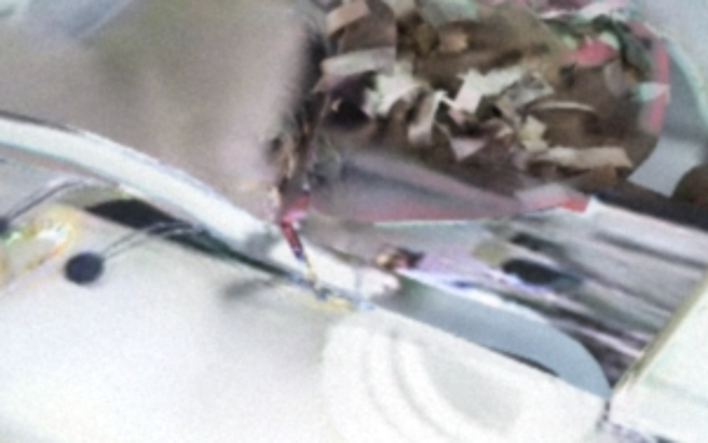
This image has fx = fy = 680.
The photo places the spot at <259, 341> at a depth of 169 millimetres.
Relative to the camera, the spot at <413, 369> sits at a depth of 160 millimetres.
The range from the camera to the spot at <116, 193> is 213 millimetres.
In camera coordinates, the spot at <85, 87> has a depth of 545 millimetres.
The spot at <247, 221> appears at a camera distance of 176 millimetres.
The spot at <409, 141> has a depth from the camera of 448 millimetres.
